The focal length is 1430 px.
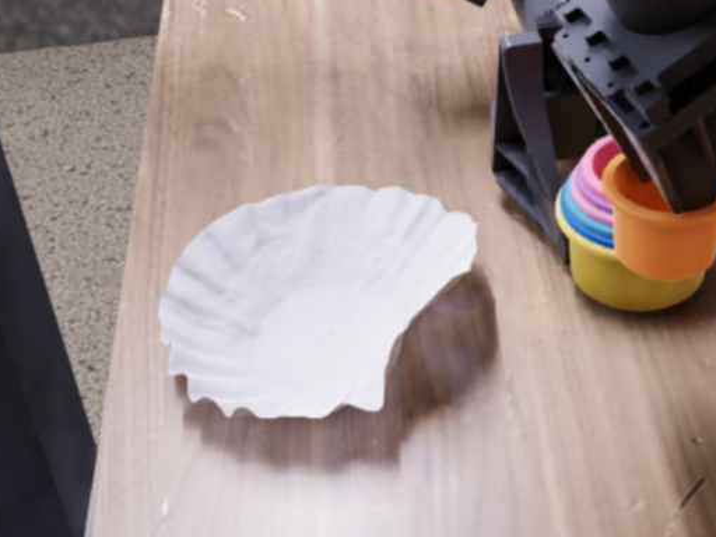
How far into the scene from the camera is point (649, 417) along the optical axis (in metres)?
0.685

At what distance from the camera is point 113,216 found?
228.9 cm

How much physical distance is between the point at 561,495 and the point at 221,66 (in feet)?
1.408

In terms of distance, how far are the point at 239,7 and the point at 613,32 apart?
1.652 ft

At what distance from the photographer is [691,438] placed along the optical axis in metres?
0.672

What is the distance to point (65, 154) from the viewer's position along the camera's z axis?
7.974ft

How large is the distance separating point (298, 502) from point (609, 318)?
0.194 metres

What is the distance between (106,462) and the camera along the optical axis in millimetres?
695

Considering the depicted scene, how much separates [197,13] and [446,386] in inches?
16.35

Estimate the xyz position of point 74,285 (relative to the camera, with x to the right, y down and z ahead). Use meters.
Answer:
(-0.428, 0.026, 2.166)

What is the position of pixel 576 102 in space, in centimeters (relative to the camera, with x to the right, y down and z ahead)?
(12.1, -9.2, 78.6)

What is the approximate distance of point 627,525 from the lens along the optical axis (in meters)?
0.637

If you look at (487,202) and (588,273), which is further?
(487,202)

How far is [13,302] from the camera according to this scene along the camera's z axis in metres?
1.063

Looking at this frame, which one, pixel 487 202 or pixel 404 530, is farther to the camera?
pixel 487 202

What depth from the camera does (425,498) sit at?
25.96 inches

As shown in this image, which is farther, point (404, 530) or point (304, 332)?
point (304, 332)
